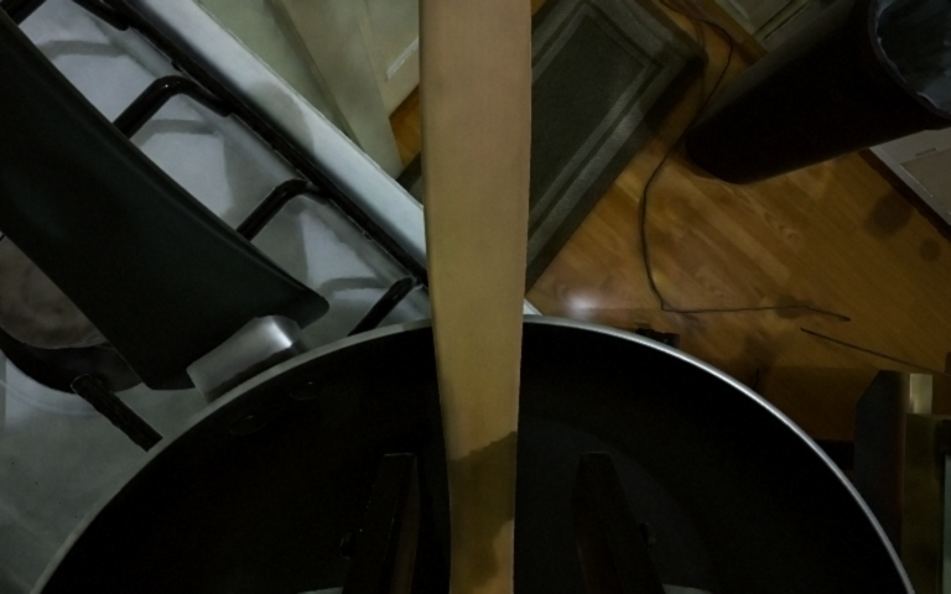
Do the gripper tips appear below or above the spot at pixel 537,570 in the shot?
Above
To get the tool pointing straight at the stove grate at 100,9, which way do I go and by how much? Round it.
Left: 16 cm, up: 12 cm
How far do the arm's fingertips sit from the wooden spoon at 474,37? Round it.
10 cm
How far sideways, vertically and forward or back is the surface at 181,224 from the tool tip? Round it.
Left: 7 cm, up: 6 cm, forward: 2 cm
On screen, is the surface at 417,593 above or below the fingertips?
Below
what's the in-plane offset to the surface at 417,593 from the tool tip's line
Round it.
Left: 3 cm, down: 8 cm
